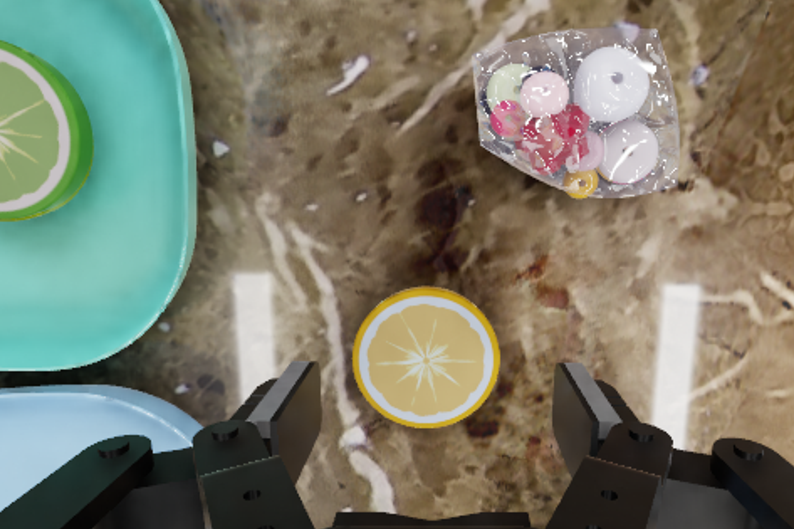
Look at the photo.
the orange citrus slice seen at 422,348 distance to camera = 7 in.
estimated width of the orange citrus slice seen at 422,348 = 2 in.
